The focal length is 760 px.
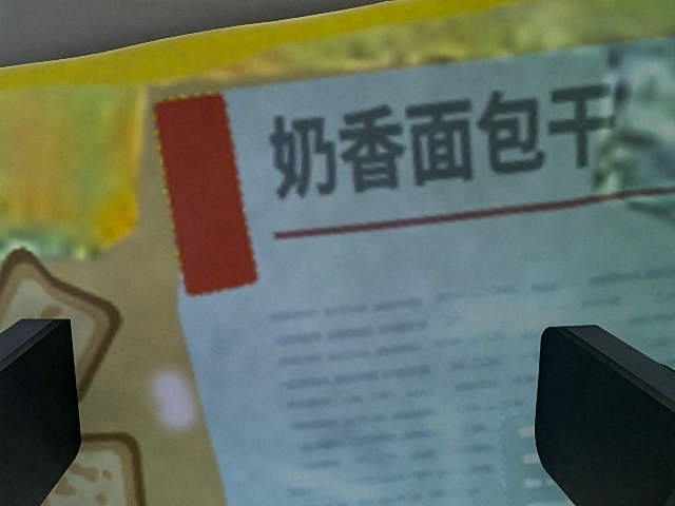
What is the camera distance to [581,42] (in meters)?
0.103

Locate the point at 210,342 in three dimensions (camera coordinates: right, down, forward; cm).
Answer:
(-1.9, 1.3, 11.5)

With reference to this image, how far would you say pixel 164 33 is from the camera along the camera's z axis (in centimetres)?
14.3

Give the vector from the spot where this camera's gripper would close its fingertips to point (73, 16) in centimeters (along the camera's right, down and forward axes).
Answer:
(-4.6, -6.4, 2.3)

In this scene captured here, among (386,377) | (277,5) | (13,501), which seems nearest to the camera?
(13,501)

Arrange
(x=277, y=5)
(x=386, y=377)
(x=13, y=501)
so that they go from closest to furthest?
(x=13, y=501), (x=386, y=377), (x=277, y=5)

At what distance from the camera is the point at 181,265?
11.2cm

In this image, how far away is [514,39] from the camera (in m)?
0.104

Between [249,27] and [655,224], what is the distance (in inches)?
2.54

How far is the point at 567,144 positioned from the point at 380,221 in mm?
28

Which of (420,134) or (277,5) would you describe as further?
(277,5)

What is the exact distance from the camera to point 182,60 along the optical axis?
0.107 m

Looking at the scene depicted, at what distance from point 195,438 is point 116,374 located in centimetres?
1.6

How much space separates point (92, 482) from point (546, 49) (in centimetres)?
9.4

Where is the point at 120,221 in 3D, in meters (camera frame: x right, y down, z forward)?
(-0.031, -0.004, 0.111)

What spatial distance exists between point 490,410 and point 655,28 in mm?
59

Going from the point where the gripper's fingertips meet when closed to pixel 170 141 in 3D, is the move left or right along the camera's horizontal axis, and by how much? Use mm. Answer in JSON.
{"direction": "left", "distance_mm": 20}

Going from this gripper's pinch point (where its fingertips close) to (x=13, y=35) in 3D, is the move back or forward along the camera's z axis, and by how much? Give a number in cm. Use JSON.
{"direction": "forward", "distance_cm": 2.4}

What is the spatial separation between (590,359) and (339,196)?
40 mm

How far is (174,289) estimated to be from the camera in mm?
113

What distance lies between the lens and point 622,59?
0.103 meters

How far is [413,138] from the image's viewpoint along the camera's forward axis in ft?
0.349

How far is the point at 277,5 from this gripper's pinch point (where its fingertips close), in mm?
69

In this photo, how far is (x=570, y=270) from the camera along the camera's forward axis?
110 mm

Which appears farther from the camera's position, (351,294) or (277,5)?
(277,5)

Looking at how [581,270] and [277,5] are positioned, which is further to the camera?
[277,5]

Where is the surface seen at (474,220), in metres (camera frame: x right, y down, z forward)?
(0.019, -0.005, 0.109)
